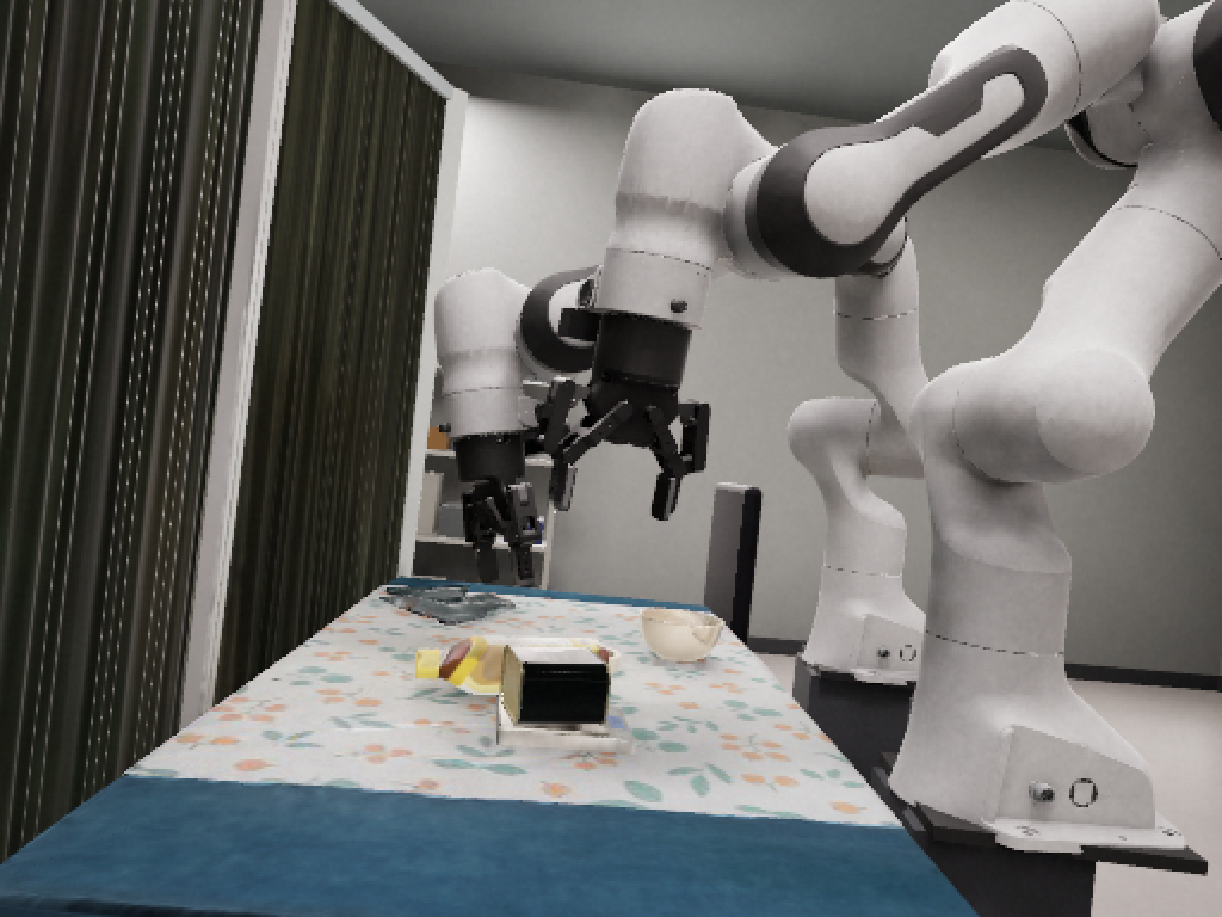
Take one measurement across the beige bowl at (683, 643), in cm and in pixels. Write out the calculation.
Actual span ≈ 10.4 cm
Edge pixels: (642, 636), (720, 636)
Apparent span = 720 - 642 = 78 px
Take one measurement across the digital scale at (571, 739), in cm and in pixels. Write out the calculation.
Actual span ≈ 12.7 cm
Edge pixels: (496, 721), (631, 732)
Apparent span = sqrt((631 - 496)^2 + (732 - 721)^2) = 135 px
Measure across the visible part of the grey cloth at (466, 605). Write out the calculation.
Actual span ≈ 19.2 cm
Edge pixels: (394, 605), (514, 605)
Apparent span = 514 - 394 = 120 px
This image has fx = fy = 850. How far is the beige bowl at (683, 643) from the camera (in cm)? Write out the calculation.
Distance = focal length * actual span / apparent span = 850 * 10.4 / 78 = 113.3 cm
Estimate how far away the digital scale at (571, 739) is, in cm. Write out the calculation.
Distance = focal length * actual span / apparent span = 850 * 12.7 / 135 = 80.0 cm
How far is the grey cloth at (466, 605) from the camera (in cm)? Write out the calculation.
Distance = focal length * actual span / apparent span = 850 * 19.2 / 120 = 136.0 cm
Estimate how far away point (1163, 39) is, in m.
0.698
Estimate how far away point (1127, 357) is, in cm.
63.5
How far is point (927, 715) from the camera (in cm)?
71.5
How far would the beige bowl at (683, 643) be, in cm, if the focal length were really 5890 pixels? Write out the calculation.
Distance = focal length * actual span / apparent span = 5890 * 10.4 / 78 = 785.3 cm
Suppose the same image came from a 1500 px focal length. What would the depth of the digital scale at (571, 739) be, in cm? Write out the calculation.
Distance = focal length * actual span / apparent span = 1500 * 12.7 / 135 = 141.1 cm
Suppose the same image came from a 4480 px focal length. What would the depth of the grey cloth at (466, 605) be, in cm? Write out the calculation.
Distance = focal length * actual span / apparent span = 4480 * 19.2 / 120 = 716.8 cm
